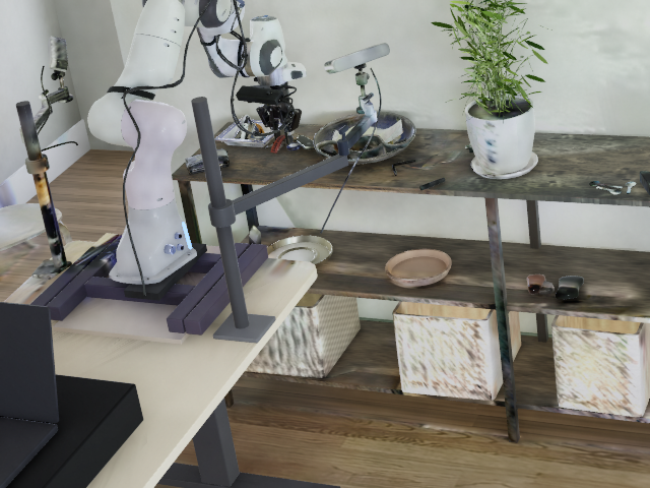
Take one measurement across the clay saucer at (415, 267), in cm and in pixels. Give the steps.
Actual size ~ 18.0 cm
Edges: (385, 267), (450, 267)
Size in pixels = 450 - 385 = 65 px
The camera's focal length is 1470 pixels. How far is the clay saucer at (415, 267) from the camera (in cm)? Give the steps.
Distance = focal length * actual size / size in pixels = 1470 * 18.0 / 65 = 407.1 cm
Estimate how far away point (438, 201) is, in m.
4.097
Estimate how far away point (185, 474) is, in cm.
389.6
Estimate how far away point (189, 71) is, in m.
4.213
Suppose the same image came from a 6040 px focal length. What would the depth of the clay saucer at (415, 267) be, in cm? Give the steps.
Distance = focal length * actual size / size in pixels = 6040 * 18.0 / 65 = 1672.6 cm
